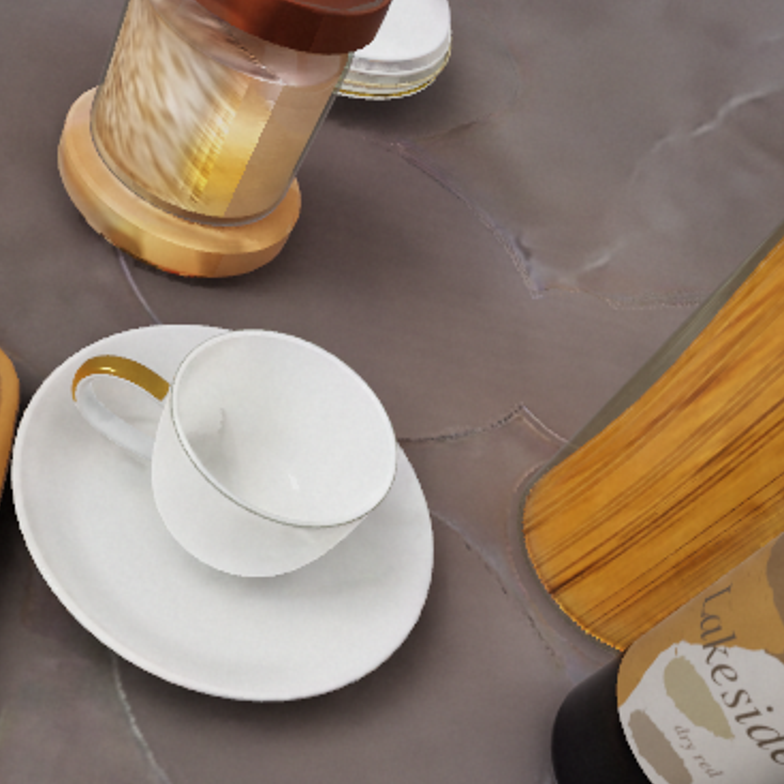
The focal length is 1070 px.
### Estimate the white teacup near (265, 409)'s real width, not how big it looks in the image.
75 millimeters

